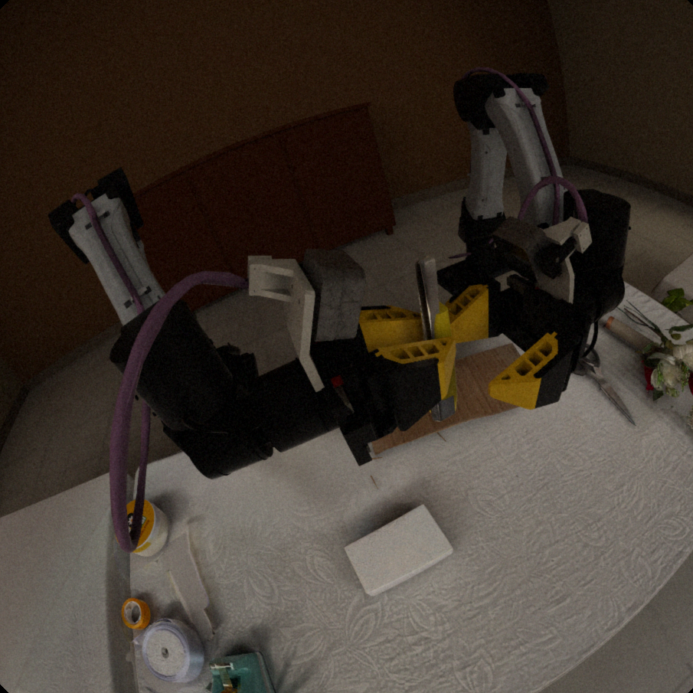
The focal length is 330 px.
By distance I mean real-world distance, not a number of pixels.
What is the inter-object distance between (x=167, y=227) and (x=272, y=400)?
5.532ft

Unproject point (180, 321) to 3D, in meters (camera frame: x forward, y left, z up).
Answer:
(0.161, 0.087, 0.013)

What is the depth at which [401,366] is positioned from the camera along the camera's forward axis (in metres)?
0.195

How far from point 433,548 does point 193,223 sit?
1741 mm

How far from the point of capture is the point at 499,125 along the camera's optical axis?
0.315 meters

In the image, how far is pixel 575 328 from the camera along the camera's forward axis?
0.681 ft

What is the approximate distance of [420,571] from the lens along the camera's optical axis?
291 millimetres

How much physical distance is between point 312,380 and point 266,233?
1684mm

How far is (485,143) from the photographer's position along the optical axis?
0.400 metres

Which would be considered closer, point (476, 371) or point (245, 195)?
point (476, 371)

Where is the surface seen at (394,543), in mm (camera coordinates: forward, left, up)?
(299, -49, -202)

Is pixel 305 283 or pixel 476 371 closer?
pixel 305 283

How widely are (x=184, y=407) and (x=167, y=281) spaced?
1769mm

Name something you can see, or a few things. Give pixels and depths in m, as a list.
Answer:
- yellow utility knife (429,307): 0.215 m
- beige roll (639,340): 0.396 m
- white block (416,546): 0.291 m
- white roll (162,639): 0.247 m
- scissors (598,377): 0.393 m

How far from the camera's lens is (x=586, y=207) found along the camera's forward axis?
0.217 meters

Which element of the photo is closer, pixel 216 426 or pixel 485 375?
pixel 216 426

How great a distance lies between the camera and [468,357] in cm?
50.7

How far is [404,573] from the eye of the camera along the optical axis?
0.893ft
